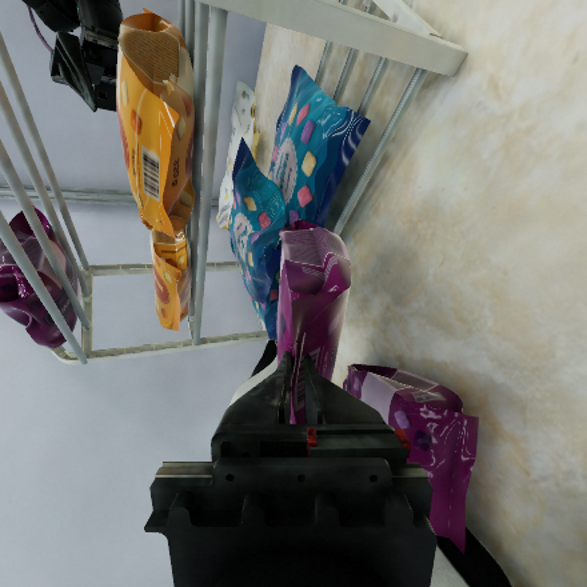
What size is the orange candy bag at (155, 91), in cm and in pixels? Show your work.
True span ~ 19.6 cm
Edges: (155, 15), (155, 230)
Span in the image = 230 - 15 = 215 px
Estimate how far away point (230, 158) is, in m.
0.780
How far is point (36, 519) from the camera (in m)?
0.530
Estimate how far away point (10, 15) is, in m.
0.529
